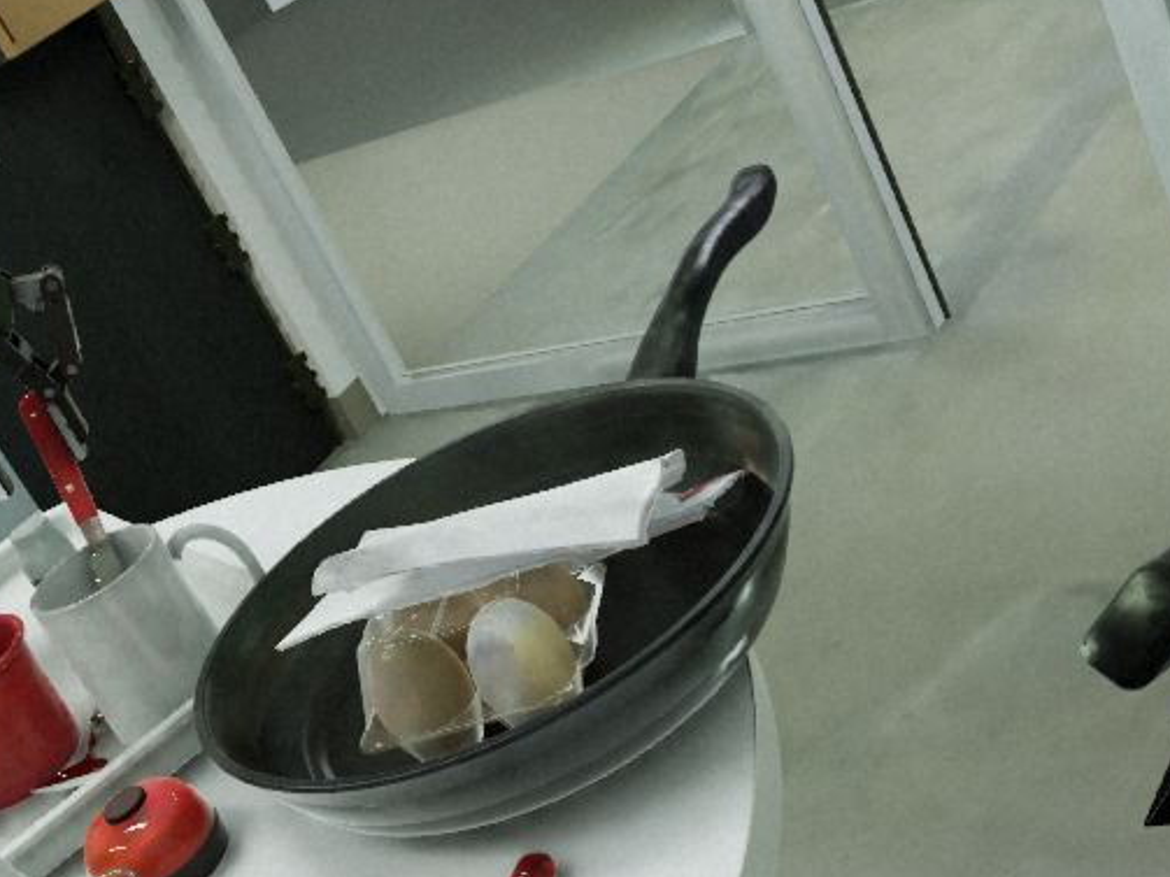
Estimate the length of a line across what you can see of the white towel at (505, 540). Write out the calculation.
Physical size: about 3.2 cm
Opposite edges: (495, 502), (515, 574)
Size in pixels = sqrt((515 - 495)^2 + (574 - 502)^2) = 75 px
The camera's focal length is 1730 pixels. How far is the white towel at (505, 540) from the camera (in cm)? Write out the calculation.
Distance from the camera = focal length * physical size / size in pixels = 1730 * 3.2 / 75 = 73.8 cm
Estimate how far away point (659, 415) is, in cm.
89.6
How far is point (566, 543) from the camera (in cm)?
70.7
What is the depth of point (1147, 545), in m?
1.874
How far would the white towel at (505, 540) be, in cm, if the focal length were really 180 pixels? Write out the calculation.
Distance from the camera = focal length * physical size / size in pixels = 180 * 3.2 / 75 = 7.7 cm
